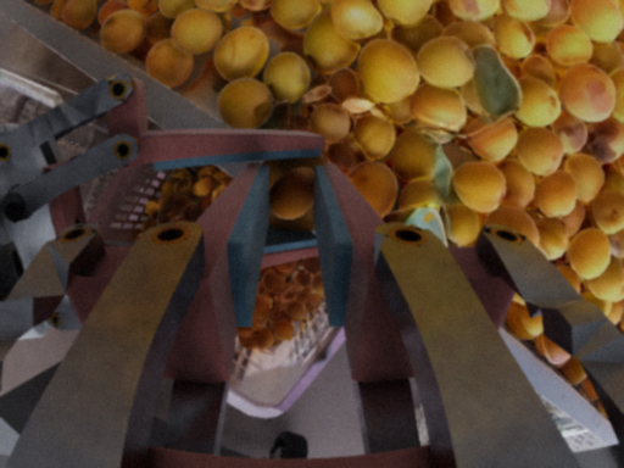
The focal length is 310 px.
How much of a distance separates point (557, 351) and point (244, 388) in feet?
1.190

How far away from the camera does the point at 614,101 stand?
11.0cm

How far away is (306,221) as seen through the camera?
12.8cm

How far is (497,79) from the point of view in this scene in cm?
14.1

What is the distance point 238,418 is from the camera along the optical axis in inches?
23.88

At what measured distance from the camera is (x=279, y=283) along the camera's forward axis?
0.434 m

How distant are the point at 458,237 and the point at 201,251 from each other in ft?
0.578

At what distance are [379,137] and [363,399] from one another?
0.169m

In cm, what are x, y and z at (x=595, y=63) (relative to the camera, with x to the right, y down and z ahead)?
(19.1, -11.5, 12.3)

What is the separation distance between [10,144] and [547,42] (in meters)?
0.266

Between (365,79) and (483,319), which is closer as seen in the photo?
(483,319)

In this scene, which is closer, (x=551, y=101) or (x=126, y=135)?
(x=126, y=135)

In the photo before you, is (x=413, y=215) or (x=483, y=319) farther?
(x=413, y=215)

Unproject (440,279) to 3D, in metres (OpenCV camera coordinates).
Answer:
(0.015, 0.005, 0.033)

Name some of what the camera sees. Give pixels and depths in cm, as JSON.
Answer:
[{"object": "apricot", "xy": [124, 38], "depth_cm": 16.3}]

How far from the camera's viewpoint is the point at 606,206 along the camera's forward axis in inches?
5.72

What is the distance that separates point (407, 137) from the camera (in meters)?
0.185

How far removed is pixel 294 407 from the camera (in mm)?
614
